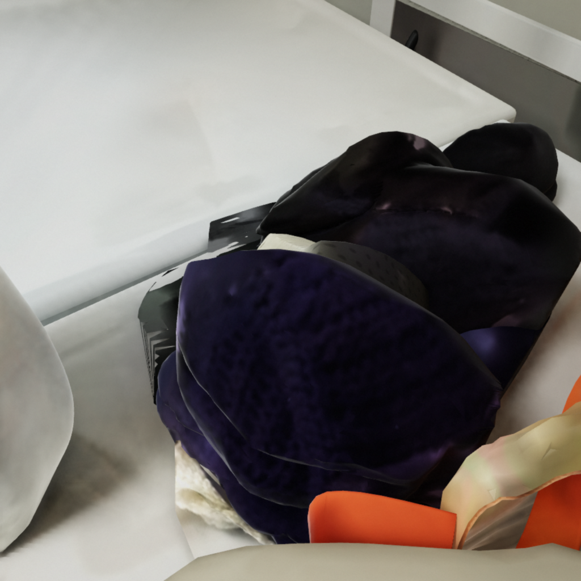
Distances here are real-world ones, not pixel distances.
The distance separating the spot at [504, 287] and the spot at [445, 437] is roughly 11.2 cm.
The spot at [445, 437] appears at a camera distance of 23.2 cm.
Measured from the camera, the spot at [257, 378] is 23.3 cm away.
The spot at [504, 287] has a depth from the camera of 30.6 cm.
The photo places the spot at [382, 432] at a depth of 22.1 cm.
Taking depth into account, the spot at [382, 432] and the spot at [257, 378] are 5.6 cm apart.
